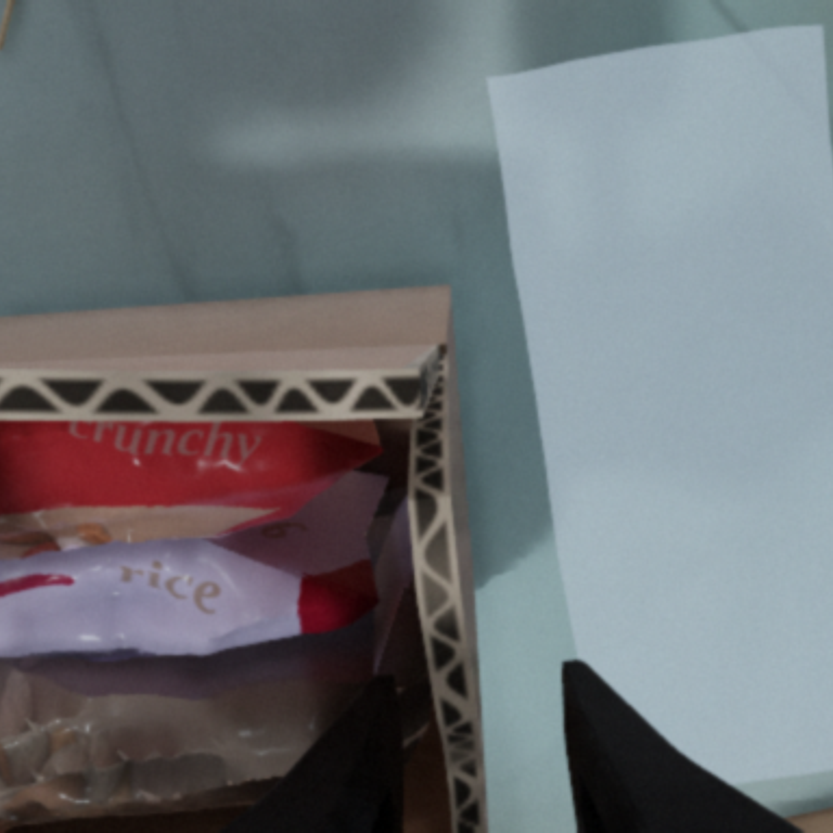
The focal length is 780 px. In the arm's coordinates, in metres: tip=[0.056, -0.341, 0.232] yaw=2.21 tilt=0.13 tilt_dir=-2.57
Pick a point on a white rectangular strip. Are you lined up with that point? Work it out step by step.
White rectangular strip: pixel (708, 504)
Going straight down, the gripper lands at: (465, 434)
Offset right in the picture ~ 0.080 m
Offset up in the picture ~ -0.030 m
Picture right, in the arm's axes = (cos(yaw), sin(yaw)) = (cos(2.21), sin(2.21)) = (-0.597, 0.803)
Picture up, in the arm's axes = (-sin(yaw), cos(yaw)) = (-0.803, -0.597)
Move = offset right * picture right + offset up * picture up = 0.080 * (-0.597, 0.803) + (-0.030) * (-0.803, -0.597) = (-0.024, 0.082) m
New position = tip + move = (0.056, -0.341) + (-0.024, 0.082) = (0.032, -0.259) m
Distance to move = sqrt((-0.024)**2 + 0.082**2) = 0.085 m
Lined up (within 0.02 m)? 0.085 >= 0.02, so no
